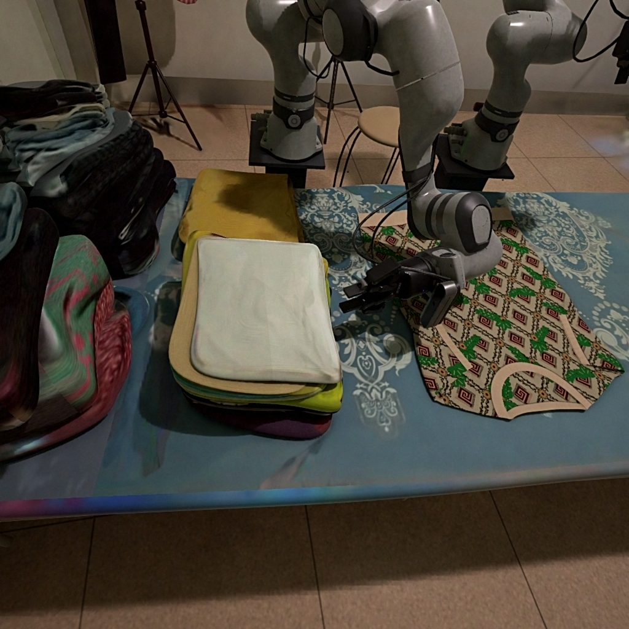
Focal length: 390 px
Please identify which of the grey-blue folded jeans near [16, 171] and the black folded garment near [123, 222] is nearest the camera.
the grey-blue folded jeans
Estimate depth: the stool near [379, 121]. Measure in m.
1.295 m
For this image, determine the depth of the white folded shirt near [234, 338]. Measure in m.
0.629 m
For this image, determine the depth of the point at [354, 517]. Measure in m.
1.004 m
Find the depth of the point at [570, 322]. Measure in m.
0.889 m
